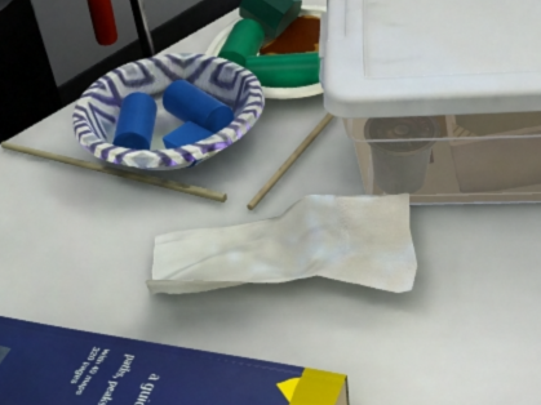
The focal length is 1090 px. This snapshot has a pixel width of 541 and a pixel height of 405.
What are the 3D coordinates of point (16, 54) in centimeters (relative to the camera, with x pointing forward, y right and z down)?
(102.0, -23.9, -13.9)

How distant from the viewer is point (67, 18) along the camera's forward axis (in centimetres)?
220.2

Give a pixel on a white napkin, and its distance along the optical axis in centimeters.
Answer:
[275,248], 73.7 centimeters

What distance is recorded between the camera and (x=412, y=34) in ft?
2.336

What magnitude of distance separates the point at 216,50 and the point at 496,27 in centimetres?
31.1

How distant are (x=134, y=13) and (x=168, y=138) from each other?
202mm

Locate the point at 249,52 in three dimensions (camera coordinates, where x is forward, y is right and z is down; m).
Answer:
(0.922, -0.018, -0.126)

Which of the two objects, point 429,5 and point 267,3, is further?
point 267,3

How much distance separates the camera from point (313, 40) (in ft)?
3.082

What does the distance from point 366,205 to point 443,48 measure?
0.117m

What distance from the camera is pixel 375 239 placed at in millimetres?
712

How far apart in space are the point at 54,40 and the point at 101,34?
1.185 metres

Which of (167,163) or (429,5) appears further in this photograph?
(167,163)

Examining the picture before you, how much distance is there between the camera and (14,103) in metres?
1.036

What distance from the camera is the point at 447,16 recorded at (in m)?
0.726

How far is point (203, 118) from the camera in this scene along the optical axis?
2.778ft

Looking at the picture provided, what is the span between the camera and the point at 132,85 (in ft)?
2.954
